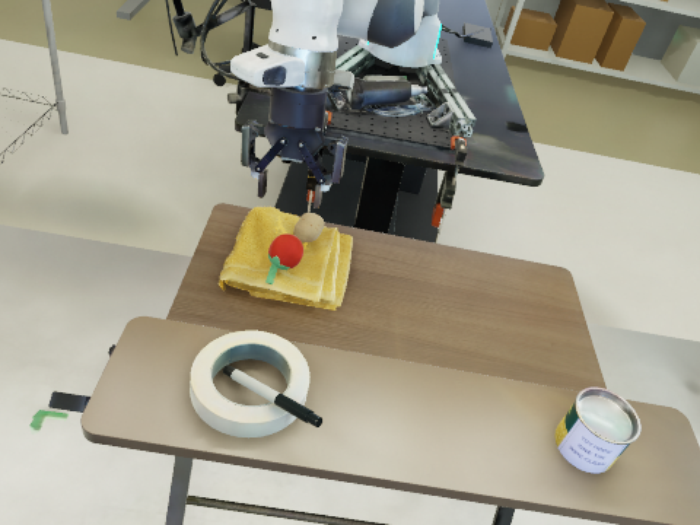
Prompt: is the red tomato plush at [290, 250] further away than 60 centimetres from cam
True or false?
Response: True.

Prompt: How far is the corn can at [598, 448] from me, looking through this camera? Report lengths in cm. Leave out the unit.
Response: 58

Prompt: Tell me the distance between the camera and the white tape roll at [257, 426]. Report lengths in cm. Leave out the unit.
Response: 56

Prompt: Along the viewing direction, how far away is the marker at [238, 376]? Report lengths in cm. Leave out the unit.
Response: 60

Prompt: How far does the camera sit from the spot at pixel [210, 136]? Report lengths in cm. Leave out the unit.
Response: 254

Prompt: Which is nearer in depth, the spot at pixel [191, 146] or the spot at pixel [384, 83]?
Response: spot at pixel [384, 83]

